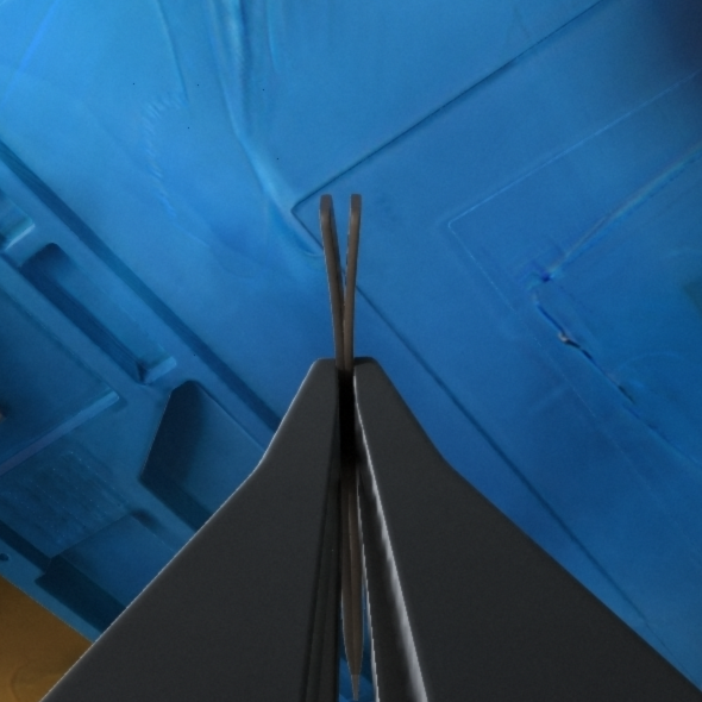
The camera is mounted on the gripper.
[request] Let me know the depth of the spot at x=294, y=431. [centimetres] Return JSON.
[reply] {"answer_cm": 9.1}
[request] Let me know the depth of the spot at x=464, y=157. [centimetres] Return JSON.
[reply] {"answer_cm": 14.8}
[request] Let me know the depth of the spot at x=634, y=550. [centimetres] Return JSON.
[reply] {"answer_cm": 21.0}
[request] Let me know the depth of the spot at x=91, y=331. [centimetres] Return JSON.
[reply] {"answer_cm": 17.1}
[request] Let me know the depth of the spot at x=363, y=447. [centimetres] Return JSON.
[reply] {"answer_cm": 9.4}
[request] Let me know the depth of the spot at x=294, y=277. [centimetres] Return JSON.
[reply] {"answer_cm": 16.4}
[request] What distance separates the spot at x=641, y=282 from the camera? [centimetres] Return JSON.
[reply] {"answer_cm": 16.2}
